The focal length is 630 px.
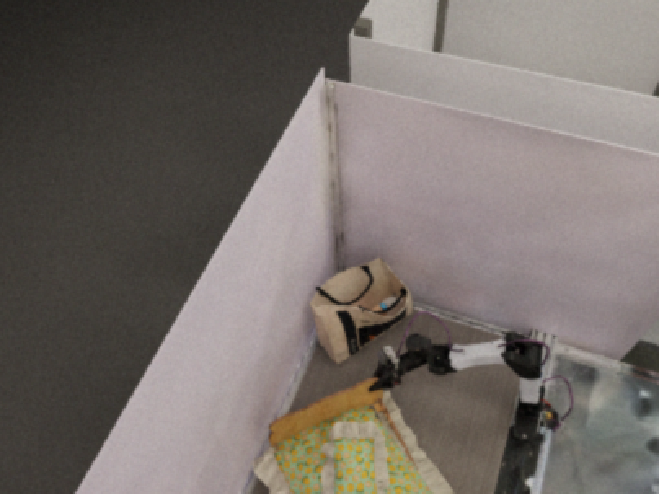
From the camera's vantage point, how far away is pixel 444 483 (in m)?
1.874

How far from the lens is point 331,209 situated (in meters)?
2.065

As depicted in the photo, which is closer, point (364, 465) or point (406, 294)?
point (364, 465)

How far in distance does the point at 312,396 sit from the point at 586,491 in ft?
2.983

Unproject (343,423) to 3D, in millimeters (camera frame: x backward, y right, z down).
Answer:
(-1865, 41, 527)

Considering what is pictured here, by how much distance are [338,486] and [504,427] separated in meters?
0.620

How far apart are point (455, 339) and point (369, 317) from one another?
360 mm

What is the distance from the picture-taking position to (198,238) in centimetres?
349.8

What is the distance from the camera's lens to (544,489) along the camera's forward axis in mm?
1927

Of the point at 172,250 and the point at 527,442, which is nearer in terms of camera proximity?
the point at 527,442

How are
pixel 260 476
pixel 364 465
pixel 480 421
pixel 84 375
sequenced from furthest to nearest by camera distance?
1. pixel 84 375
2. pixel 480 421
3. pixel 260 476
4. pixel 364 465

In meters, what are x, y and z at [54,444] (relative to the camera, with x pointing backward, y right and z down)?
(-2.856, -1.263, 0.908)

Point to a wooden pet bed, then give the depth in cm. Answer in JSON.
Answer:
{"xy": [283, 424], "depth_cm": 185.8}

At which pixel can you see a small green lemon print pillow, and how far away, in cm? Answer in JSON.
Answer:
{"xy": [356, 481], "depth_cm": 176.4}

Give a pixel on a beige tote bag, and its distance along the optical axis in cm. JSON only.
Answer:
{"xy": [371, 300], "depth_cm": 226.9}

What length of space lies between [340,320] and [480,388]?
1.747 feet

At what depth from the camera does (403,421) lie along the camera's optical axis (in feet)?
6.800

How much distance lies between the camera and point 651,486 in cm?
191.9

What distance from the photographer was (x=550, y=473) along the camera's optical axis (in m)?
1.955

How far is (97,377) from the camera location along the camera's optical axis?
304.0 centimetres
